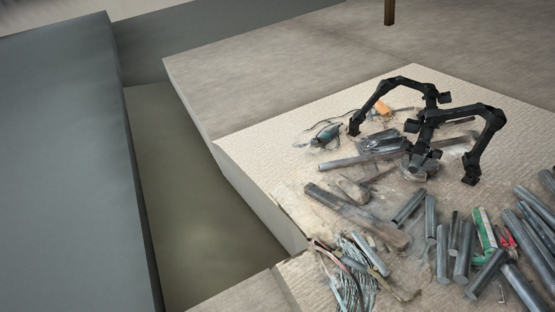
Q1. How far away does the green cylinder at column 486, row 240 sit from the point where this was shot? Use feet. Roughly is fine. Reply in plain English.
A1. The distance from the camera to the green cylinder at column 486, row 240 is 4 feet.

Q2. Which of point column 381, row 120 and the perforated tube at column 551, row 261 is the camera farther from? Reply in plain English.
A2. In terms of distance to the camera, between point column 381, row 120 and the perforated tube at column 551, row 261 the larger belongs to point column 381, row 120.

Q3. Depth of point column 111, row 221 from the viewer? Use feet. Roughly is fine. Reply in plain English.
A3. Point column 111, row 221 lies at roughly 6 feet from the camera.

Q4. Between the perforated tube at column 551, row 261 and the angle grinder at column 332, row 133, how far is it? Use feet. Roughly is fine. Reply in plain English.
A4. The Euclidean distance from the angle grinder at column 332, row 133 to the perforated tube at column 551, row 261 measures 4 feet.

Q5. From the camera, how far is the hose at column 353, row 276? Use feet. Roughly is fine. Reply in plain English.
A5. From the lens, the hose at column 353, row 276 is about 4 feet away.

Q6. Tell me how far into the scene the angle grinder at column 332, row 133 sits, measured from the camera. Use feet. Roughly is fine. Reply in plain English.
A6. The picture puts the angle grinder at column 332, row 133 at a depth of 7 feet.

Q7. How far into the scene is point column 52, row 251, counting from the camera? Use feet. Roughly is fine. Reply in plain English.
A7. The picture puts point column 52, row 251 at a depth of 6 feet.

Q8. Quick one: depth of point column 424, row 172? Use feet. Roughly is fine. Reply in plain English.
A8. Relative to the camera, point column 424, row 172 sits at a depth of 5 feet.

